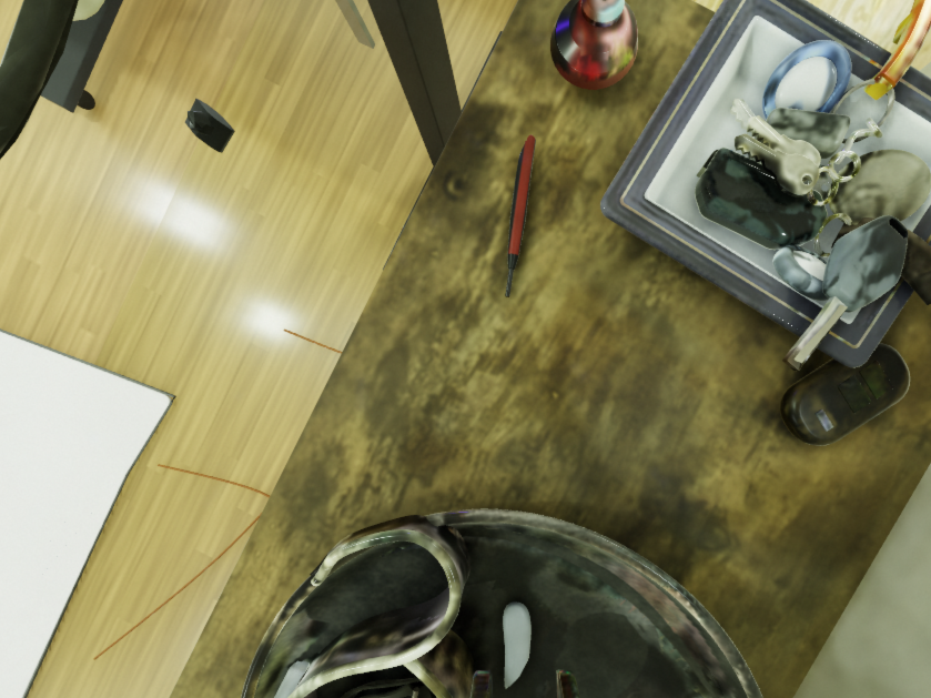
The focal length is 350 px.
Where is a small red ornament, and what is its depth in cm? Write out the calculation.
Position in the image: (580, 54)
Edges: (565, 5), (629, 69)
Apparent span = √((629 − 565)² + (69 − 5)²) = 91 px
Physical span ≈ 4.6 cm
Distance = focal length × physical span ÷ apparent span = 350 × 4.6 ÷ 91 = 17.7 cm
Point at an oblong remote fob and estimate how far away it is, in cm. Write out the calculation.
Position in the image: (741, 179)
Edges: (696, 173), (818, 232)
Apparent span = √((818 − 696)² + (232 − 173)²) = 136 px
Physical span ≈ 7.2 cm
Distance = focal length × physical span ÷ apparent span = 350 × 7.2 ÷ 136 = 18.5 cm
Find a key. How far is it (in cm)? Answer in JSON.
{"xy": [870, 256], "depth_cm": 16.6}
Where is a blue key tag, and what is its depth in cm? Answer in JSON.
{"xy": [813, 81], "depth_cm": 17.8}
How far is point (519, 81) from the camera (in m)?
0.205
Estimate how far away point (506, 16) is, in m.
0.930
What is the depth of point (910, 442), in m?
0.209
